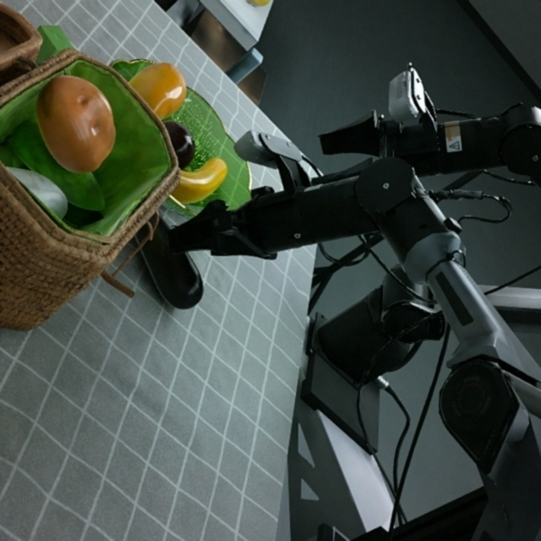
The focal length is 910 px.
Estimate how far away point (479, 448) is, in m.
0.666
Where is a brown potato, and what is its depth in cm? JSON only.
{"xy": [84, 139], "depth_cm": 81.8}
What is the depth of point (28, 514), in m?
0.701
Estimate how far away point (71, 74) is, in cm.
88.0
